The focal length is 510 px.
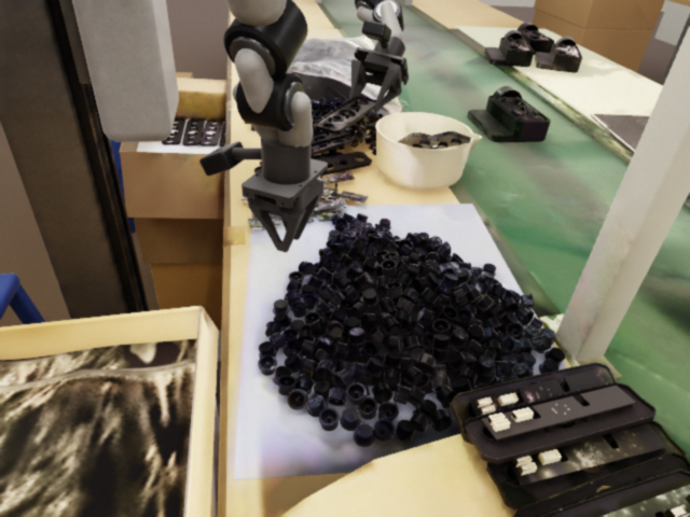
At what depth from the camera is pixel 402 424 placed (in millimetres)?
485

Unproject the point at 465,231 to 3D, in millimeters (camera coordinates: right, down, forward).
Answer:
(192, -44, 806)

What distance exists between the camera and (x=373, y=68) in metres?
0.953

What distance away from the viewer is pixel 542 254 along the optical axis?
76.7 cm

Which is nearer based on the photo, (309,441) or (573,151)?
(309,441)

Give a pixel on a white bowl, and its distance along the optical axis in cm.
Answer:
(424, 162), 86.6 cm

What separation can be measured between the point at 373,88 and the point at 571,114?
536mm

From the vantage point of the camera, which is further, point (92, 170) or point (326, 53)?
point (326, 53)

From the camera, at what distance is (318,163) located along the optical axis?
24.57 inches

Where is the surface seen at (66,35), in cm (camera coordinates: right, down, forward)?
(-36.2, -29.1, 65.7)

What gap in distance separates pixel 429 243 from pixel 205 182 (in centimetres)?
68.8

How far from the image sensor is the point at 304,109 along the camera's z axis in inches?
19.75

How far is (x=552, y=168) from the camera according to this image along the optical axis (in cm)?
102.3

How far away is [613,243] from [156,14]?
61.6 cm

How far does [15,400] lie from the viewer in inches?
18.88

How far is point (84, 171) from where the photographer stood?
2.488 ft

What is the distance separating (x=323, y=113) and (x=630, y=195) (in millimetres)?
740

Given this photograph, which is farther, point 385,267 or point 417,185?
point 417,185

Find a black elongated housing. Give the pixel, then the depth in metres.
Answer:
[534, 433], 0.454 metres
